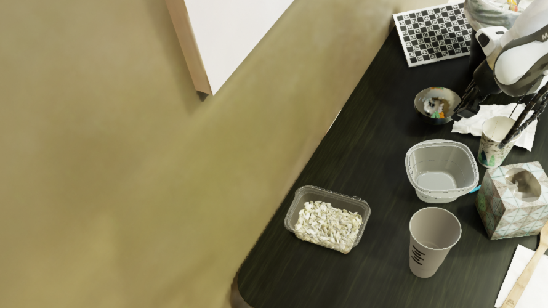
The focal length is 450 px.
| the clear plastic container at 447,177 width | 165 mm |
| the tissue box at 521,220 or the small shiny metal bowl farther away | The small shiny metal bowl |
| the clear plastic container at 447,177 camera depth | 1150 mm |
| true width of the tall grey cup at 433,234 | 88 mm |
| range to the tall grey cup at 433,234 | 971 mm |
